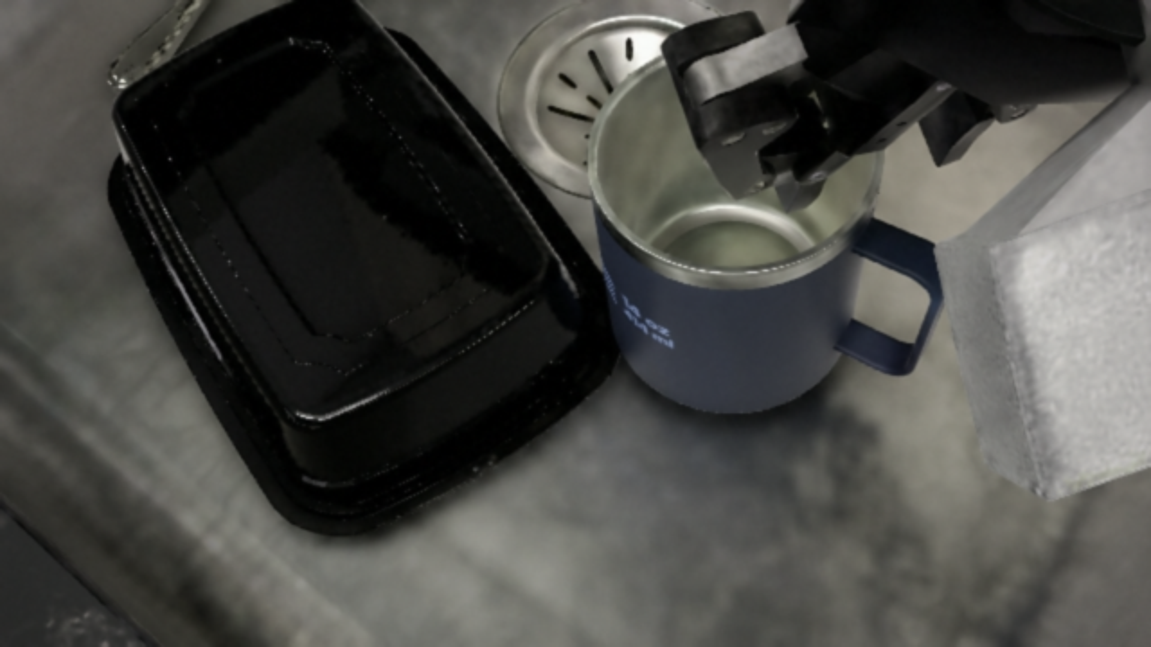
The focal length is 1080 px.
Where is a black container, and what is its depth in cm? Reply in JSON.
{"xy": [425, 277], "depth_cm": 37.6}
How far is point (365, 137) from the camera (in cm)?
40.7
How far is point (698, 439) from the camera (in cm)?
39.3
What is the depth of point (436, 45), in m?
0.493
